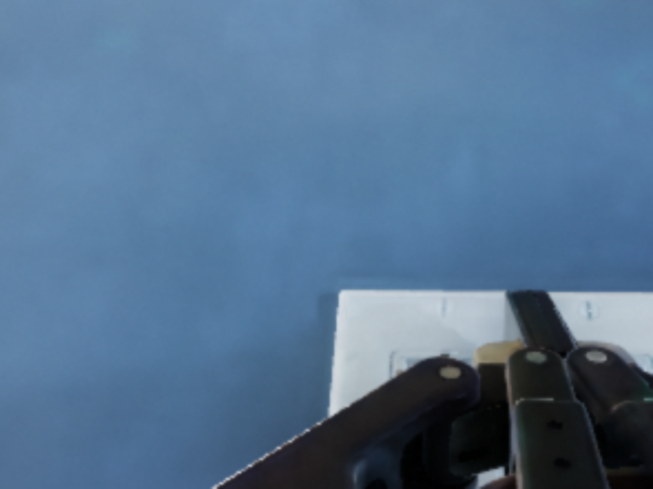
[INFO] relative depth point (530, 315) wrt point (361, 445): 0.047 metres
[INFO] relative depth point (651, 321) wrt point (539, 381): 0.064 metres
[INFO] relative depth point (490, 414) wrt point (572, 472): 0.033 metres
[INFO] Euclidean distance point (572, 472) to point (450, 428): 0.035 metres
[INFO] point (450, 428) depth from viewpoint: 0.110 metres
[INFO] spatial distance point (490, 414) to point (539, 381): 0.012 metres
[INFO] Euclidean distance point (651, 321) to point (530, 315): 0.060 metres
